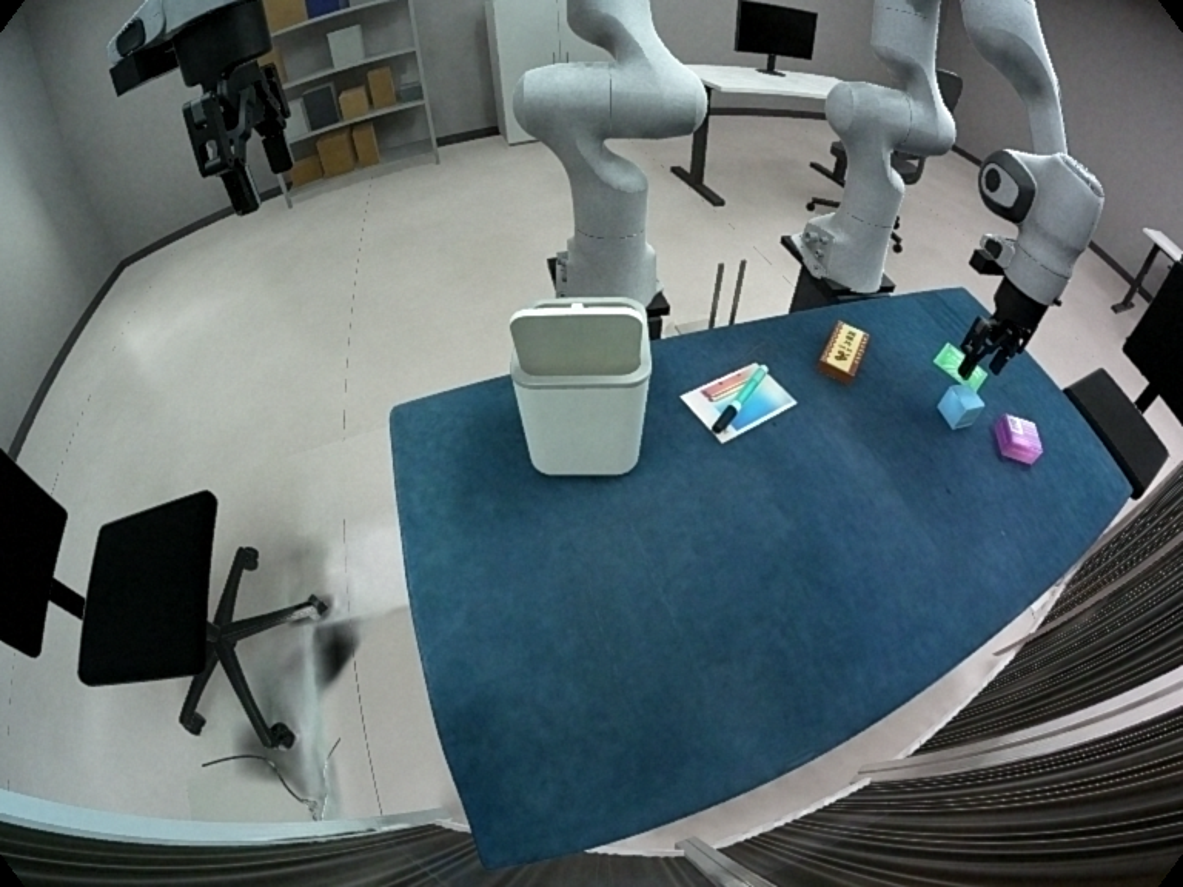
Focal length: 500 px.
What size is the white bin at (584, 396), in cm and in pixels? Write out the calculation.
Physical span ≈ 20.3 cm
Opposite edges: (580, 297), (580, 473)
Span in pixels = 473 − 297 = 176 px
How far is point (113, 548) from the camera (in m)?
0.786
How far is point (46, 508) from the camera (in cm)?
65.3
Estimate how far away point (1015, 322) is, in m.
0.455
